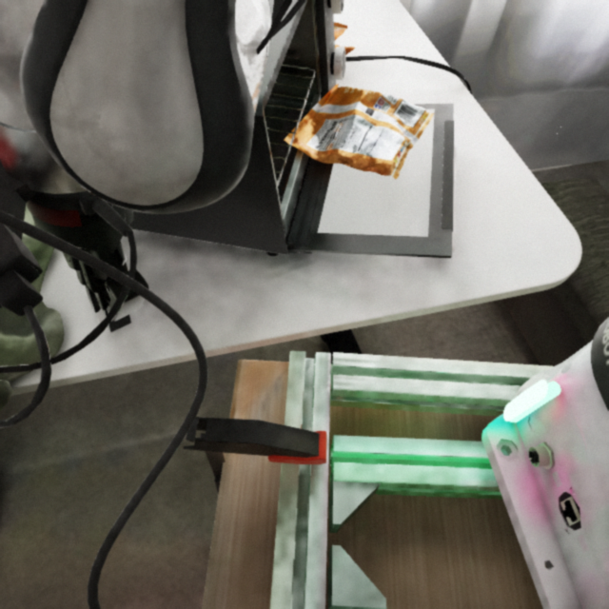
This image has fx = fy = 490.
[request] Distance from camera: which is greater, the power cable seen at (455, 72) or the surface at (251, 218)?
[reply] the power cable seen at (455, 72)
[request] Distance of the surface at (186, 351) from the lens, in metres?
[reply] approximately 0.493 m
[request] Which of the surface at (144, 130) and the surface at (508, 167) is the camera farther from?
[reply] the surface at (508, 167)
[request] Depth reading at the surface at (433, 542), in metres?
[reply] approximately 0.396 m
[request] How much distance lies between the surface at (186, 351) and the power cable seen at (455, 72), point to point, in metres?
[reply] approximately 0.604 m
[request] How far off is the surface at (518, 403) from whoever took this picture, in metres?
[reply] approximately 0.360 m
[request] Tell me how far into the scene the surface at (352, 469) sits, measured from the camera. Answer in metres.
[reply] approximately 0.389 m
